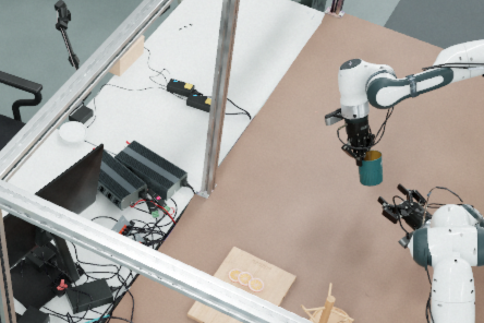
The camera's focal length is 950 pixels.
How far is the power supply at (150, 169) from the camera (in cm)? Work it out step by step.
Real span ≈ 25.7 cm
Edges: (122, 150), (179, 188)
Span in pixels = √((179 − 122)² + (188 − 150)²) = 69 px
Distance from the camera = focal length × real span / span in pixels = 950 × 25.7 / 69 = 353.8 cm
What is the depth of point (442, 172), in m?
3.499
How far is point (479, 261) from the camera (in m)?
2.526
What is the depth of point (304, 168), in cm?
349.7
